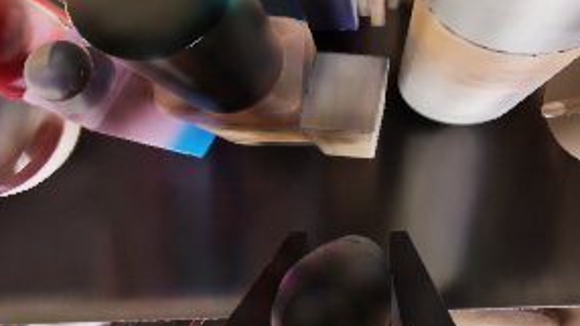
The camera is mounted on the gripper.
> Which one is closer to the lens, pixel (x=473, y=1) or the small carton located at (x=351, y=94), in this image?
Pretty sure it's pixel (x=473, y=1).
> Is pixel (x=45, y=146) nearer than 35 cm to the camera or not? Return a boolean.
True
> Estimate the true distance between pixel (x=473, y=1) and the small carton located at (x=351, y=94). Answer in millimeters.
The distance is about 40 mm.
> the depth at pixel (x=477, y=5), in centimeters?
About 7.6 cm from the camera.
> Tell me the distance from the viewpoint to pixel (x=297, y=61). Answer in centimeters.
11.7 cm, roughly.
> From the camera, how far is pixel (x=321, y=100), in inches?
That's 4.4 in.
